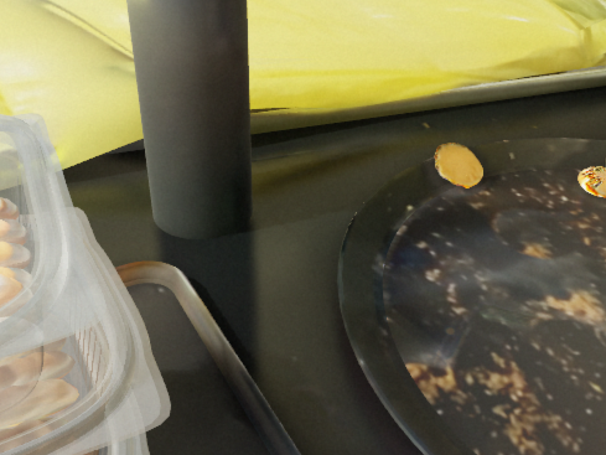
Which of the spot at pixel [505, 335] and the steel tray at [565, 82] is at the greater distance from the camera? The steel tray at [565, 82].
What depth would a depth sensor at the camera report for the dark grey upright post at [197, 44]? 37.9 cm.
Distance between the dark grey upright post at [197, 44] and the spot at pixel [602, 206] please 32.4 cm.
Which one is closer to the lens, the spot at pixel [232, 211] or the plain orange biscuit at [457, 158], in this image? The spot at pixel [232, 211].
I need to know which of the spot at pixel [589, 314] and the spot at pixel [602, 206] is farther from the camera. The spot at pixel [602, 206].
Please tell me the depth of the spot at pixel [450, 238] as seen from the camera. 46.0 cm.
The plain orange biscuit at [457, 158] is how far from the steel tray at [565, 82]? 23.0 cm.
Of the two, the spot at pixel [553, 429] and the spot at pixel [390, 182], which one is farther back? The spot at pixel [390, 182].
